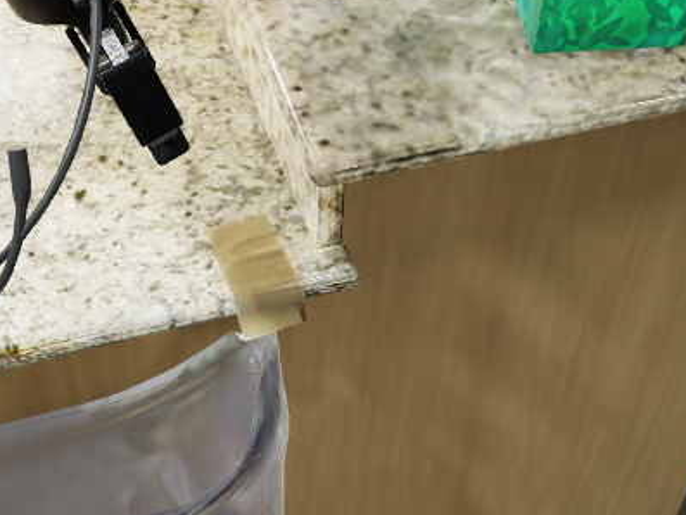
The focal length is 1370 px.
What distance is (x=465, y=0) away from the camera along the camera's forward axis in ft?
3.404

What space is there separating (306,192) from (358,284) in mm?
79

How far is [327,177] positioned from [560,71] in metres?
0.198

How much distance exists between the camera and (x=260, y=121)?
110.8cm

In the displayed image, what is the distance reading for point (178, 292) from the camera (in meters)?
0.985

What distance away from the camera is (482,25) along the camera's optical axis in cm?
101.9

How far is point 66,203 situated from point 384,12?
281 millimetres

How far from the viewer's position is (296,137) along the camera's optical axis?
94.2 cm

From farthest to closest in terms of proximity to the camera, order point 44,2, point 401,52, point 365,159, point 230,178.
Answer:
point 230,178 → point 401,52 → point 365,159 → point 44,2

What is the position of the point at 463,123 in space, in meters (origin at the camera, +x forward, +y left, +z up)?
(0.948, -0.084, 0.093)

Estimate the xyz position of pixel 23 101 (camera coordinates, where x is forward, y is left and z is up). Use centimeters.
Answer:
(111.2, 26.1, 12.8)

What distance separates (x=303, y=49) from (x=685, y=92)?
0.904ft

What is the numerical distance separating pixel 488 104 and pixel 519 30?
87mm

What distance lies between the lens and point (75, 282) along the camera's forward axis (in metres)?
0.987

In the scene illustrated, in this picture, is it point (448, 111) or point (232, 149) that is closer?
point (448, 111)

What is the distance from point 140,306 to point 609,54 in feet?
1.269

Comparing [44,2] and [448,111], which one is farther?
[448,111]

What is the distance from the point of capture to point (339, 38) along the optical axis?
1.002m

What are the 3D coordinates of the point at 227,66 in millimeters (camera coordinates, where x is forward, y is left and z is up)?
(1151, 98, 161)

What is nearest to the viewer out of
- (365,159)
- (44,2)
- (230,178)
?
(44,2)

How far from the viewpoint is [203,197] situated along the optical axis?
1.049 metres

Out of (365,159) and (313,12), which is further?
(313,12)

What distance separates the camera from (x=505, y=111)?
0.958m
